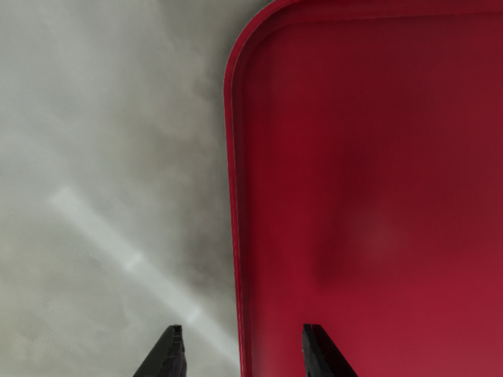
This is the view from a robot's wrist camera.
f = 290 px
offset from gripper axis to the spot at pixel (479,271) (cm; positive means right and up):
(8.2, 1.4)
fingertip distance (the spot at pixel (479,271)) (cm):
8.5
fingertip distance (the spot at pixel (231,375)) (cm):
4.4
